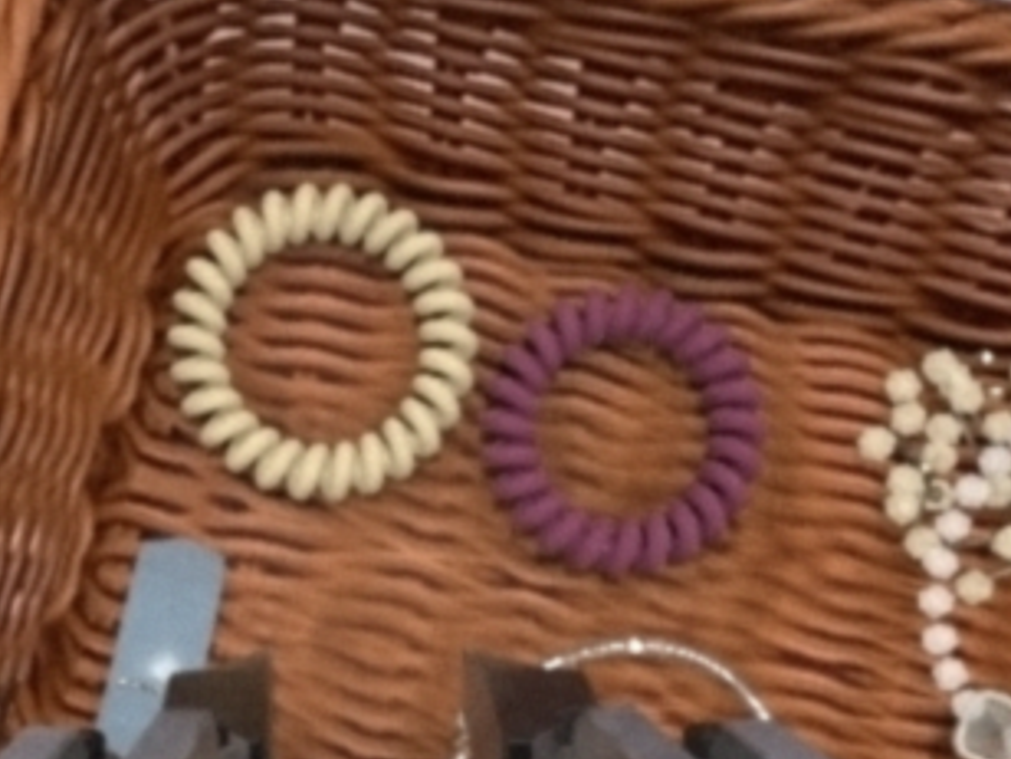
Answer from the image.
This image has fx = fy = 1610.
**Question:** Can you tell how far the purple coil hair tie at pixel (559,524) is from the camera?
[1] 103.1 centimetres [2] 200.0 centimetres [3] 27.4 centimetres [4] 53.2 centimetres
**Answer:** 3

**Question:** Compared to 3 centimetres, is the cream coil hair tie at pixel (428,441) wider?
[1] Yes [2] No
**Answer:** 1

